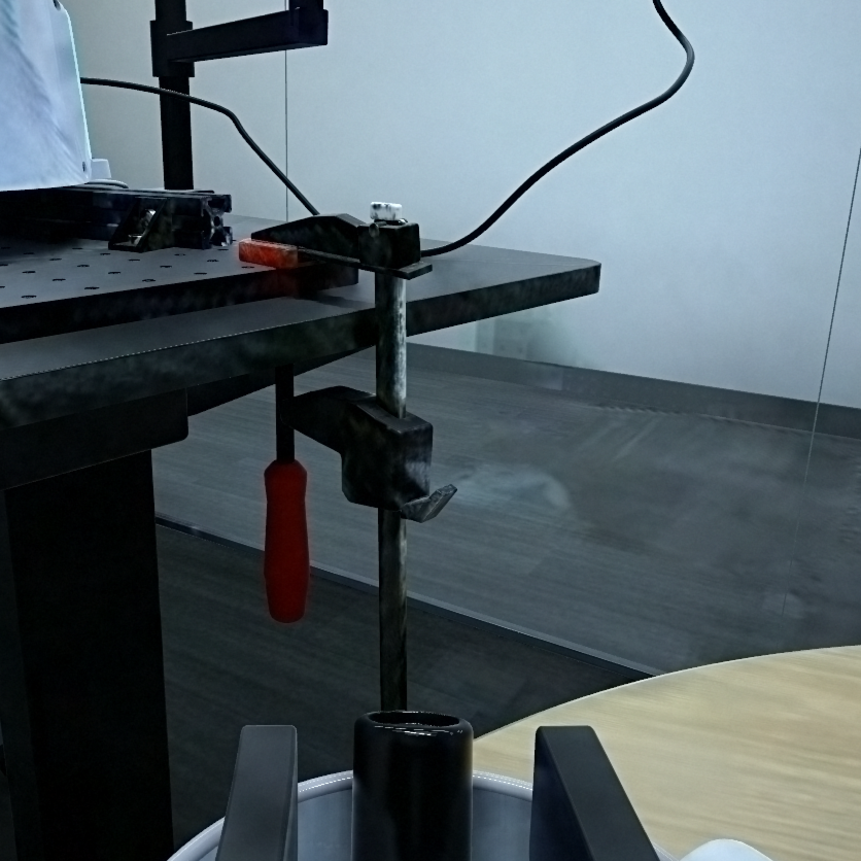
how far ahead of the gripper tips is the point at (67, 818) along its axis
I need it in inches. A rough figure will do. -> 10
How far sideways must you move the gripper to be aligned with the point at (107, 173)? I need it in inches. A rough figure will do. Positive means left. -> 5
How far left/right must the TCP travel to sit in line with the point at (67, 818)? I need it in inches. A rough figure will do. Use signs: + is left. -> 5
